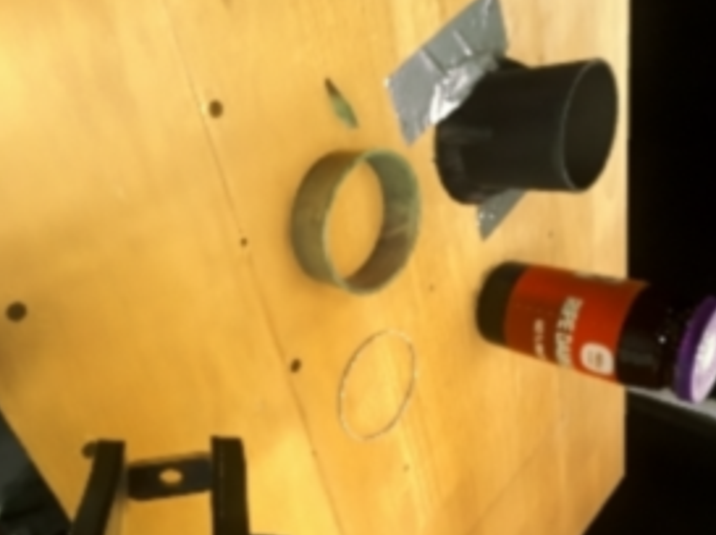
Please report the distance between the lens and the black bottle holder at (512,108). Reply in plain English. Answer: Relative to the camera, the black bottle holder at (512,108) sits at a depth of 36.1 centimetres.
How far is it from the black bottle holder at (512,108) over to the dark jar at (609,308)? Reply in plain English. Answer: A straight line from the black bottle holder at (512,108) to the dark jar at (609,308) would be 14.7 centimetres long.
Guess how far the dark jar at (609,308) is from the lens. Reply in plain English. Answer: The camera's distance to the dark jar at (609,308) comes out to 40.9 centimetres.
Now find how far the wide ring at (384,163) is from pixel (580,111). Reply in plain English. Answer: The distance from pixel (580,111) to the wide ring at (384,163) is 15.9 centimetres.
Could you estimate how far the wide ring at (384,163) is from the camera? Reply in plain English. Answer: The z-distance from the camera to the wide ring at (384,163) is 32.4 centimetres.
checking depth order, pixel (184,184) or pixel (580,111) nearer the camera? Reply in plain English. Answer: Between pixel (184,184) and pixel (580,111), the lens is nearest to pixel (184,184).
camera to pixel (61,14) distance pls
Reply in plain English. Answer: From the look of it, pixel (61,14) is 17.5 centimetres from the camera.
